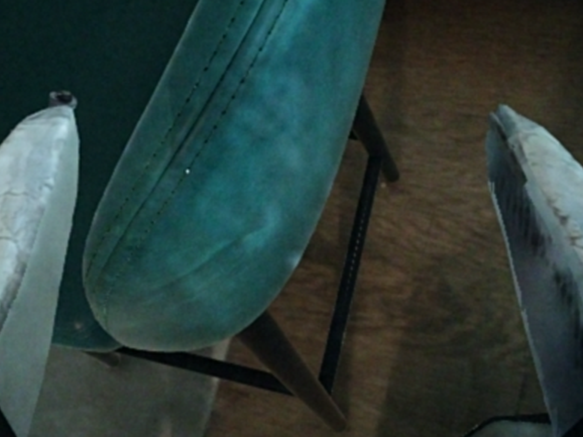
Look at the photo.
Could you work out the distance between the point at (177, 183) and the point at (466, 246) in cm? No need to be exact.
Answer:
around 86 cm
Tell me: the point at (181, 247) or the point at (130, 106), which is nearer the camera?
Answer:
the point at (181, 247)
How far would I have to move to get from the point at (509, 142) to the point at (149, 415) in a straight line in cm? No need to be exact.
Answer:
around 93 cm
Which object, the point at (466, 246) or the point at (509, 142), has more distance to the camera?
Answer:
the point at (466, 246)
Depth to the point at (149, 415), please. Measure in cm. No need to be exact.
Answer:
around 95 cm
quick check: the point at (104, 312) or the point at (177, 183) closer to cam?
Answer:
the point at (177, 183)
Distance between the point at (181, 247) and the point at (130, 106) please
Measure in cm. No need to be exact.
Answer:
around 22 cm
